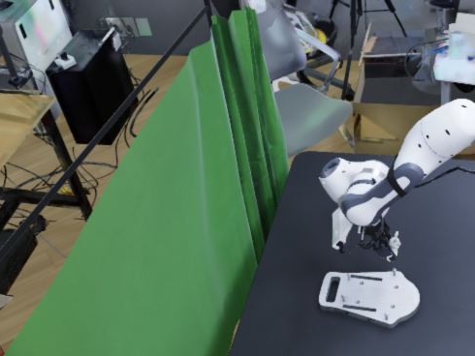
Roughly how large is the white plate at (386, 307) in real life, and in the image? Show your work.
True size ≈ 28.6 cm
Opposite edges: (323, 279), (419, 305)
Size in the image = √((419 − 323)² + (305 − 279)²) = 99 px
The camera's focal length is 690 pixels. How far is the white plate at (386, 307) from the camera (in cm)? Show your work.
Distance from the camera = focal length × true size ÷ size in the image = 690 × 28.6 ÷ 99 = 199.3 cm
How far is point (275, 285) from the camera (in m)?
2.03
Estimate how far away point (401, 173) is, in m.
1.55
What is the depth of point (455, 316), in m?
1.89
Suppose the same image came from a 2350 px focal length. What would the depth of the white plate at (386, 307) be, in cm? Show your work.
Distance from the camera = focal length × true size ÷ size in the image = 2350 × 28.6 ÷ 99 = 678.9 cm
